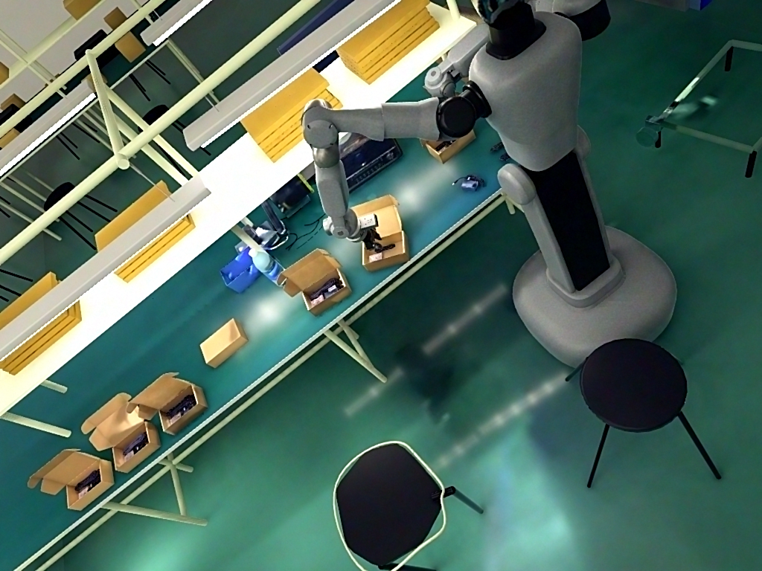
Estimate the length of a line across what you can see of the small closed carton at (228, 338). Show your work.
Actual size ≈ 18.5 cm
Edge pixels: (204, 358), (243, 327)
Size in pixels = √((243 − 204)² + (358 − 327)²) = 50 px
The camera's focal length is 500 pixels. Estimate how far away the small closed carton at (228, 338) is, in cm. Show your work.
Distance from the camera = focal length × actual size / size in pixels = 500 × 18.5 / 50 = 185.0 cm
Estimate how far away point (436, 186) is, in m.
1.945
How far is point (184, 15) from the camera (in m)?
1.841
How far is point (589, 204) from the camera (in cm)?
167.0
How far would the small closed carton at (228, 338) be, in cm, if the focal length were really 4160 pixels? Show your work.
Distance from the camera = focal length × actual size / size in pixels = 4160 × 18.5 / 50 = 1539.2 cm
